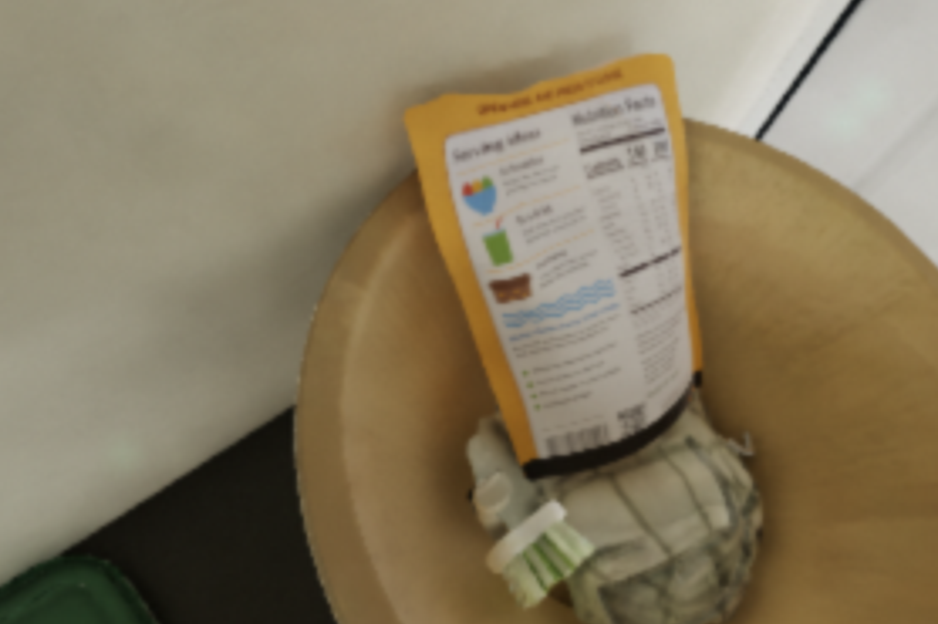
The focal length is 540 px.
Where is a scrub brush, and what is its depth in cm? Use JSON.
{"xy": [548, 551], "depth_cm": 21.3}
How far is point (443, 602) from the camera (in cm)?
21.1
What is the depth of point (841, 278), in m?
0.296
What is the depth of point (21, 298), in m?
0.159
